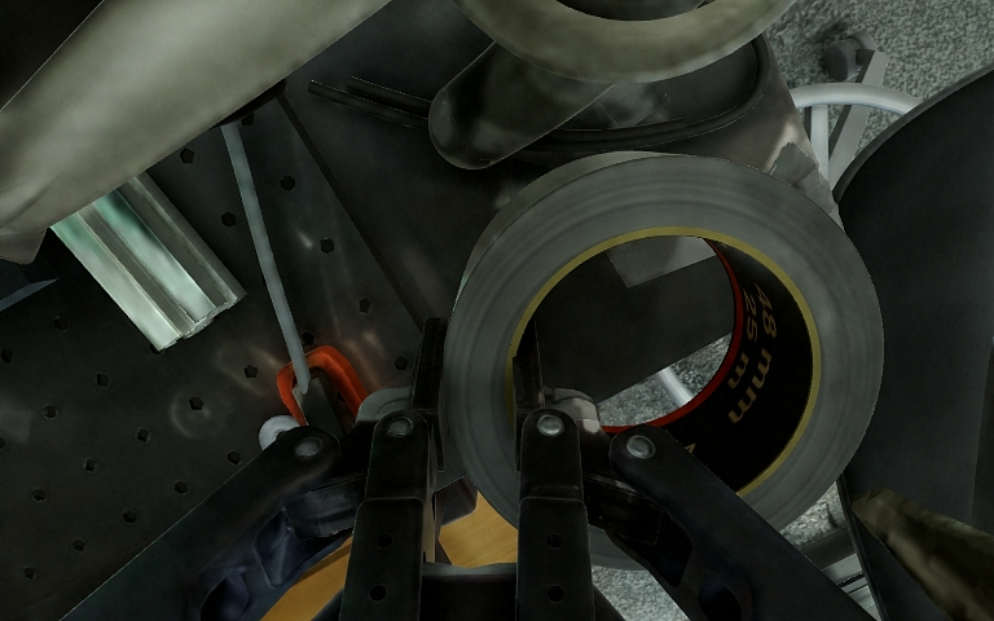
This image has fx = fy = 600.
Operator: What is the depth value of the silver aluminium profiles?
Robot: About 19.6 centimetres from the camera.
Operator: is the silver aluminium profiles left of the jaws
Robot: yes
